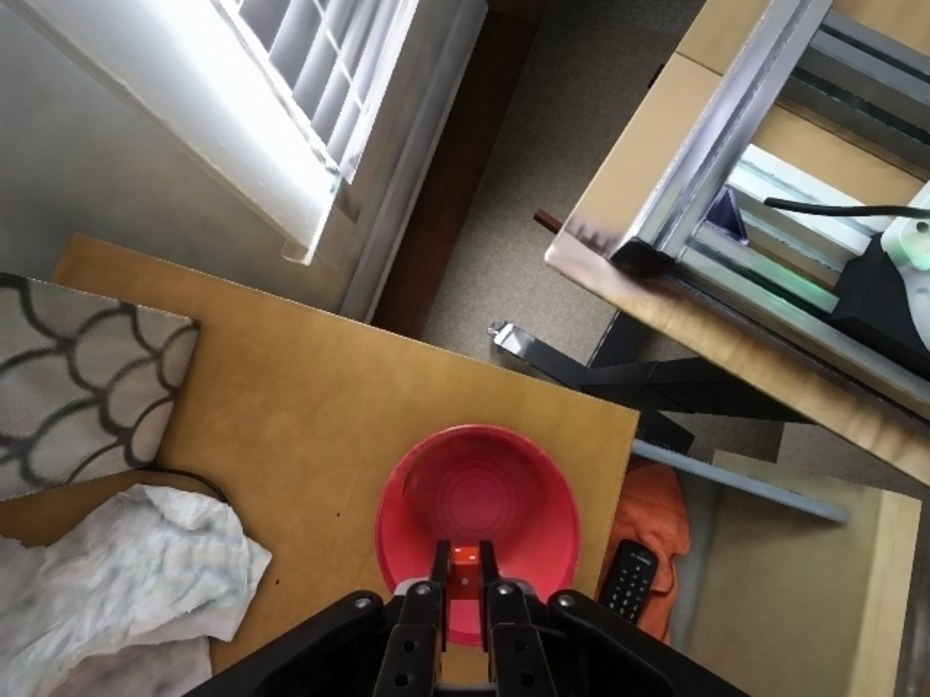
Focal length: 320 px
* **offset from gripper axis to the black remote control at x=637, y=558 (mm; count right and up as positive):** [+219, -128]
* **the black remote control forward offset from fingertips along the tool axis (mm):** 280
